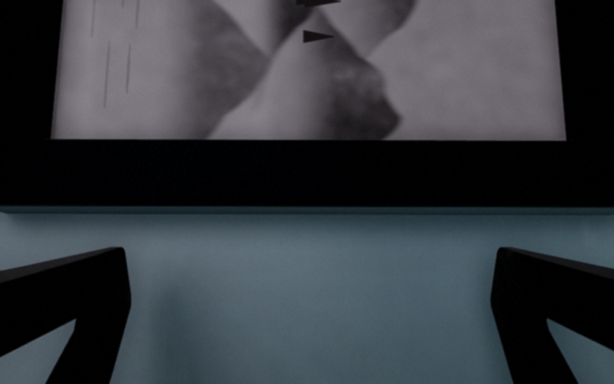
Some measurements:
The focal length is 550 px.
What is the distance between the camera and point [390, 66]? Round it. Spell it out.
Thirteen centimetres.

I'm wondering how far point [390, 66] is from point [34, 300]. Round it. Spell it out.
Nine centimetres.

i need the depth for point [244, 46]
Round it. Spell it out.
Thirteen centimetres.

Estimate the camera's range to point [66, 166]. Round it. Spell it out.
Twelve centimetres.

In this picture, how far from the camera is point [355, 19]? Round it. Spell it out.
Fourteen centimetres.

